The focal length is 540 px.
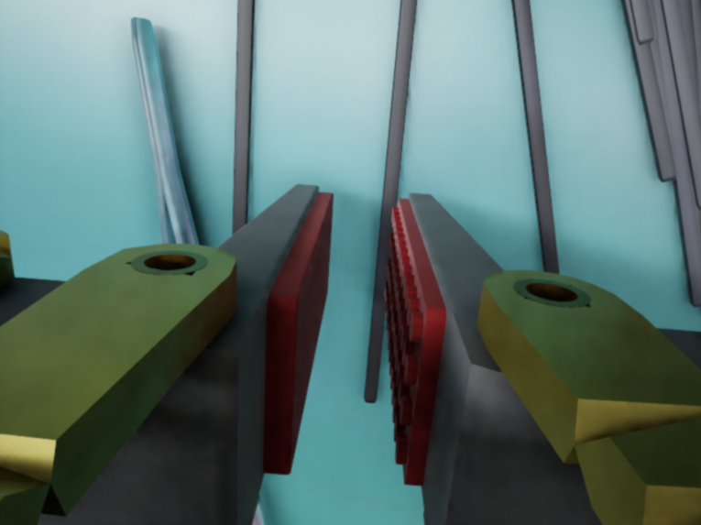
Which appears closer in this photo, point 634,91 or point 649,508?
point 649,508

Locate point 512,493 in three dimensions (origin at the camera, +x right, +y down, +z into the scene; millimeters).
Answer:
(13, 18, 43)

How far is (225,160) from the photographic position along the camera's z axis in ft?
0.41

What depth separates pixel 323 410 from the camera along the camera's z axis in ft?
0.48

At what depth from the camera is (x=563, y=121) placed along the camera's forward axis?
4.75 inches

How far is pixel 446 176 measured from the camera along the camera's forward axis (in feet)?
0.41

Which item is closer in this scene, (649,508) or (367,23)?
(649,508)

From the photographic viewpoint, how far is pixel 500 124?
121mm

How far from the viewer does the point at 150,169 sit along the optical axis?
0.417 ft

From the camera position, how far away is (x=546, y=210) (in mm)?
125

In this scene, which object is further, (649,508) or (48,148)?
(48,148)

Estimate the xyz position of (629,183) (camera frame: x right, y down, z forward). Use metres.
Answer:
(0.064, -0.018, 0.124)

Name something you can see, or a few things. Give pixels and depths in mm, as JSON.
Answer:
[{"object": "thin dark strip", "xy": [374, 366], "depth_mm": 139}, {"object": "metal tweezers", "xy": [159, 135], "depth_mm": 115}]

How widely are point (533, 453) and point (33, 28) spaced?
131 millimetres

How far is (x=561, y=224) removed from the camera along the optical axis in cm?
12.8

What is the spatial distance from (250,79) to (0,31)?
0.184 feet

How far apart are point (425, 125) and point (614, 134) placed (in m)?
0.04
